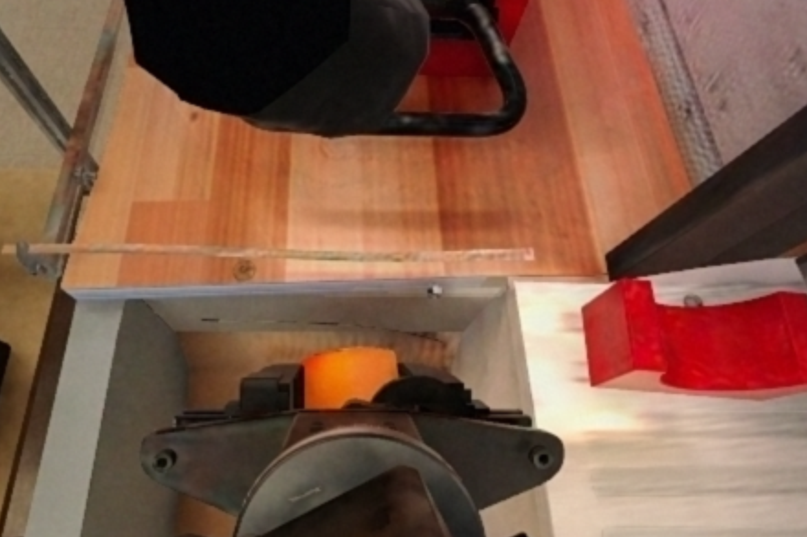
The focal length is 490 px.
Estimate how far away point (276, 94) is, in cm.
2.3
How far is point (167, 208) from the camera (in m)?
0.193
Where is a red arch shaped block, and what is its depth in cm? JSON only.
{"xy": [701, 349], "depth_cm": 16.7}
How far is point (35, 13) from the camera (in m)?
0.959
